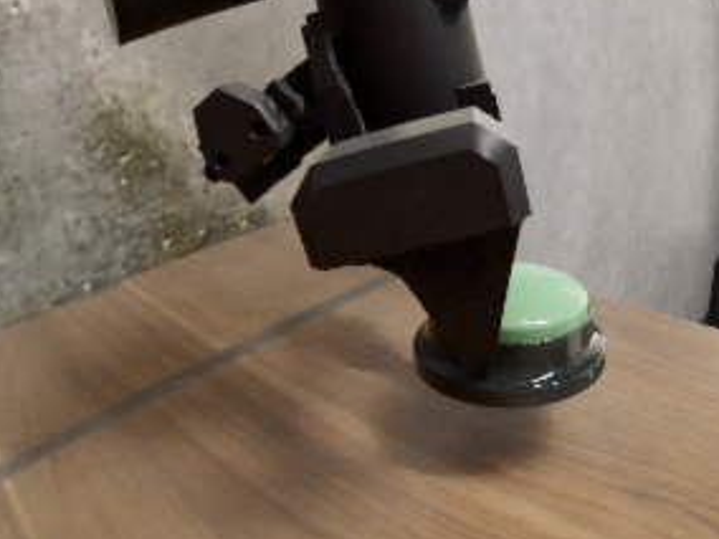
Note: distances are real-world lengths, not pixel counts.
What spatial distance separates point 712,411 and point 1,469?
40.3 centimetres

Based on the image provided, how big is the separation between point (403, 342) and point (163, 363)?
6.56 inches

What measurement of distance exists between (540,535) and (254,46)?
554 millimetres

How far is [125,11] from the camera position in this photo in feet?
0.525

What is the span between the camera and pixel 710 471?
221mm

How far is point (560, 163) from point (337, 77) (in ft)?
3.125

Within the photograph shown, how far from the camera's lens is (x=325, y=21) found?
0.645 feet

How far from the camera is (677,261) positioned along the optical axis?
1676mm

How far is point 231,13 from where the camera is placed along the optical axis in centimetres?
57.1

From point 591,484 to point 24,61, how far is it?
53.7 cm

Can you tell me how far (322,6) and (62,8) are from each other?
39.1 centimetres

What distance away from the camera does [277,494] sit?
0.255 m

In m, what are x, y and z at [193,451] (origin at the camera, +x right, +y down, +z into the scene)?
(-0.091, 0.092, 0.292)

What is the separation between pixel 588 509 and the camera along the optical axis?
21.7cm

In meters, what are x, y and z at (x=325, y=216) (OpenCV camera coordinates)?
(-0.009, -0.014, 0.150)

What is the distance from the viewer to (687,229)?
5.540ft

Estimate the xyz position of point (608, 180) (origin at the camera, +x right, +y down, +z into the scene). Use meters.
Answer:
(0.550, -0.207, 1.215)

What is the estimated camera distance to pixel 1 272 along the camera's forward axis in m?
0.472
